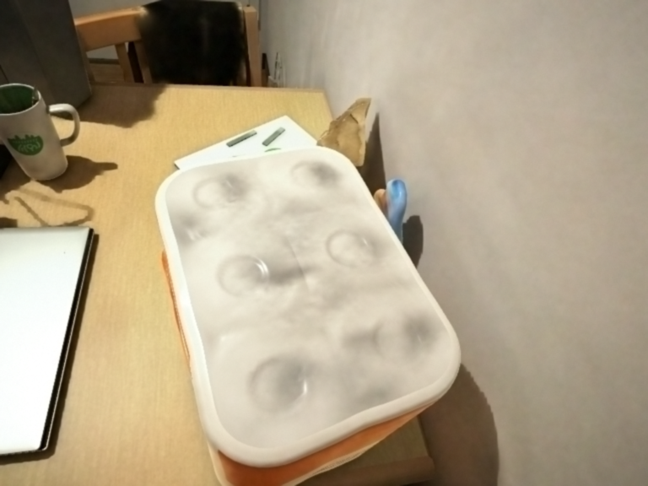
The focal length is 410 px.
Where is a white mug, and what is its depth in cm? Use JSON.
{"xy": [23, 129], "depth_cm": 65.9}
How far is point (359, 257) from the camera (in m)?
0.397
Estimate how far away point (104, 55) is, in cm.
222.8
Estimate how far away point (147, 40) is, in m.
1.000
